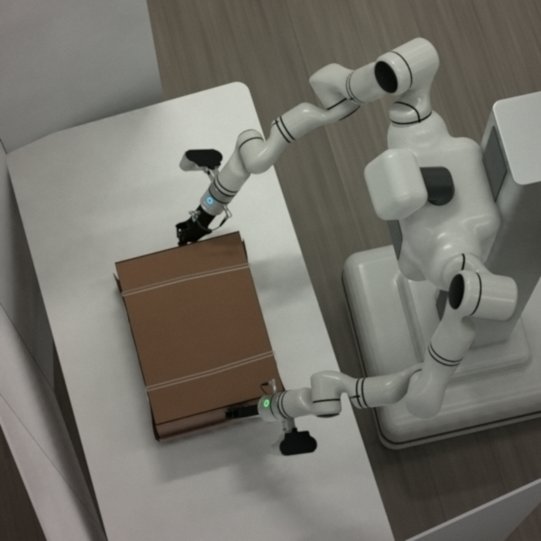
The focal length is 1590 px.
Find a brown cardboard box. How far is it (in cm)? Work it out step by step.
Position in the image: (211, 298)
Endpoints: (176, 246), (223, 426)
Span in pixels = sqrt((223 - 176)^2 + (426 - 246)^2) = 186 px
True span: about 40.9 cm
Distance from the camera = focal length * true span / span in pixels = 1590 * 40.9 / 186 = 349.6 cm
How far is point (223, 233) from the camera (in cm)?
364.8
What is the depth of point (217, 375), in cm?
339.5
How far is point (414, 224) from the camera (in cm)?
300.4
